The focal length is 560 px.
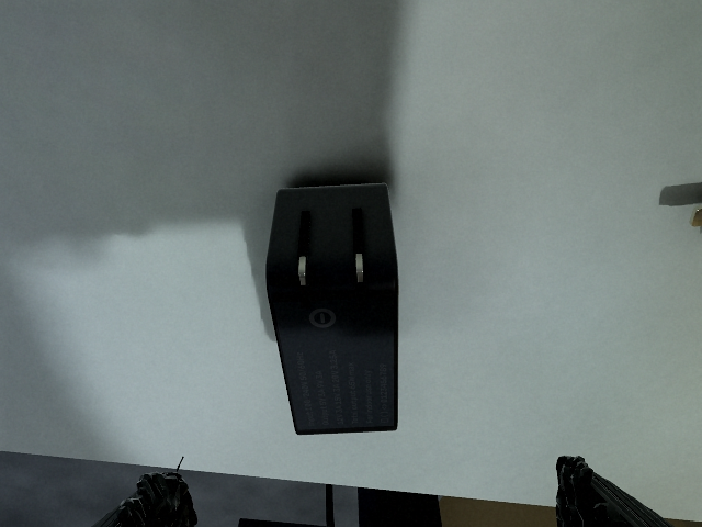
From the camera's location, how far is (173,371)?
20.2 cm

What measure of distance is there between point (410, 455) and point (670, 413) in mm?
108

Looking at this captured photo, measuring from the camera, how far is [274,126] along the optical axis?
14.1cm

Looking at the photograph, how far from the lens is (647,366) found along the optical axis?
207 mm

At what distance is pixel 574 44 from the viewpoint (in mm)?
130

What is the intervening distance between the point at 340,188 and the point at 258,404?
0.354 ft

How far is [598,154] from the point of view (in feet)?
0.489

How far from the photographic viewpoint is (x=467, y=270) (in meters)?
0.174

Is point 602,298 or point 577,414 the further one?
point 577,414

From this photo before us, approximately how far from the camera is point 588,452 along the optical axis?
9.65 inches

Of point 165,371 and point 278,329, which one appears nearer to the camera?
point 278,329

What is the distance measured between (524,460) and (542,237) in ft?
0.416

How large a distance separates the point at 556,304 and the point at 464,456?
3.70 inches

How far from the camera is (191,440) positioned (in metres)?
0.231

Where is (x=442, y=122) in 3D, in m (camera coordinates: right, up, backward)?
(0.023, 0.036, -0.142)

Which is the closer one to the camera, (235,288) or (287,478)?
(235,288)

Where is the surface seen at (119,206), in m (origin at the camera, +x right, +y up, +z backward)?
(-0.065, 0.016, -0.156)
